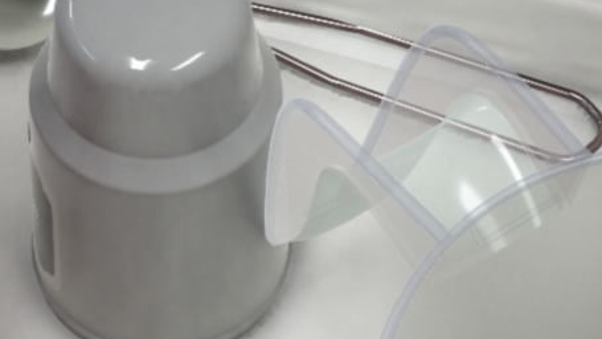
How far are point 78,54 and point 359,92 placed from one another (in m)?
0.093

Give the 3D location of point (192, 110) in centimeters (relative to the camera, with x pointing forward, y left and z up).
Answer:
(20.4, 1.5, 0.8)

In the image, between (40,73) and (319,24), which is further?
(319,24)

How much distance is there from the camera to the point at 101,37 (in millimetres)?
199

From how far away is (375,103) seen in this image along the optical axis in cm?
28.4

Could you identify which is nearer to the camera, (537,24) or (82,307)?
(82,307)

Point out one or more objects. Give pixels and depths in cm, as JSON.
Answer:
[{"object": "grey pepper shaker", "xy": [142, 260], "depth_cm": 22.5}]

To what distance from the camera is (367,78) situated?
0.288 m

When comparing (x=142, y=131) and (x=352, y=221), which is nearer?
(x=142, y=131)

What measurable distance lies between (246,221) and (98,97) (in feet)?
0.121

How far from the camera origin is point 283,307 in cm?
25.9

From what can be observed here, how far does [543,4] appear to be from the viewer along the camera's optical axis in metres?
0.275

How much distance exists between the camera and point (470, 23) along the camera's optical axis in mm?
282

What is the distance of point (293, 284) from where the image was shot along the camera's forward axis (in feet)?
0.857

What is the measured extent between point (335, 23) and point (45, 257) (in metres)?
0.082

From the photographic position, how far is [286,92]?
0.285 metres

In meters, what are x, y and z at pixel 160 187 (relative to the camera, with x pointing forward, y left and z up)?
(0.211, 0.021, -0.003)
